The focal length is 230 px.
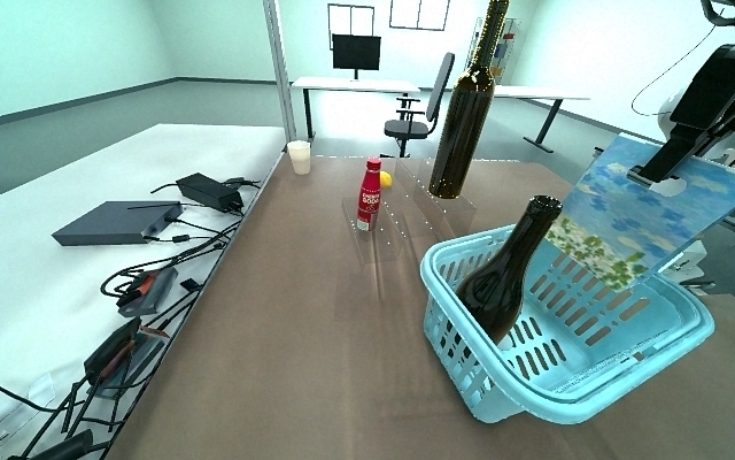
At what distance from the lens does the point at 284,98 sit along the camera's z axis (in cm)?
94.3

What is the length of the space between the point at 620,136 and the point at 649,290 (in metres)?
0.23

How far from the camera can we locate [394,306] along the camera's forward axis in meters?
0.48

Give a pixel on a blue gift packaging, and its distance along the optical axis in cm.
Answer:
(618, 213), 29.0 cm

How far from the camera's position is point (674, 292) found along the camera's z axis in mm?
313

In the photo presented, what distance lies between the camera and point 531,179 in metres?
0.97

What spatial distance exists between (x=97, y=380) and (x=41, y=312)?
254 millimetres

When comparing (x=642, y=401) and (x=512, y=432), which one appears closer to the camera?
(x=512, y=432)

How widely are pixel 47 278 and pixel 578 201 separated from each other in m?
0.98

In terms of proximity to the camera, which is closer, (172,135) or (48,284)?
(48,284)

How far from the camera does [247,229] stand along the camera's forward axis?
62.9 centimetres

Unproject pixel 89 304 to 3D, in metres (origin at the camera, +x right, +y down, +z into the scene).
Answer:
(-0.531, 0.141, 0.447)

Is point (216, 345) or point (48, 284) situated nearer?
point (216, 345)

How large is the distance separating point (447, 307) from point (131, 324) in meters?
0.50

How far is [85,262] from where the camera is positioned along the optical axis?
0.52 meters

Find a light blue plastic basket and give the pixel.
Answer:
(603, 381)

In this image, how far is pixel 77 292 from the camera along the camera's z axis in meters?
0.47

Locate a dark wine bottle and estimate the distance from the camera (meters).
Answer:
(507,275), 0.284 meters

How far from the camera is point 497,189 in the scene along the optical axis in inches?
35.20

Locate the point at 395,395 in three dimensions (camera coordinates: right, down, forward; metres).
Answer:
(0.043, 0.251, 0.357)
